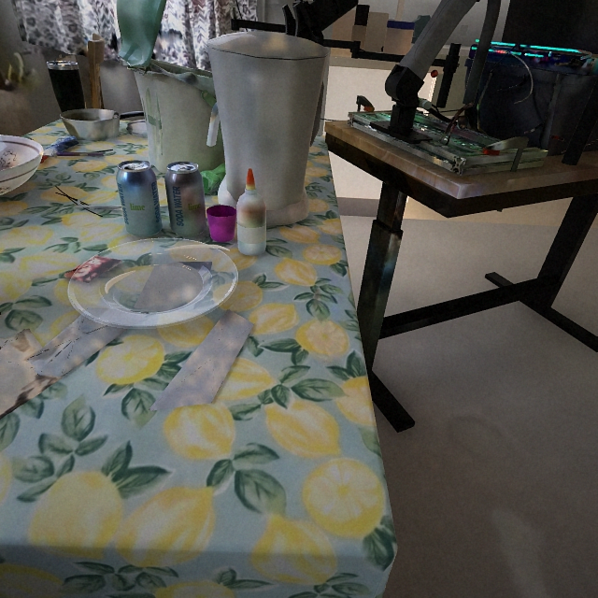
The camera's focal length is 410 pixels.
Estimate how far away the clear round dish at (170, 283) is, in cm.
56.9
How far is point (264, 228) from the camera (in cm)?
69.8
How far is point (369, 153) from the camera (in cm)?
115.2
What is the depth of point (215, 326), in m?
0.549
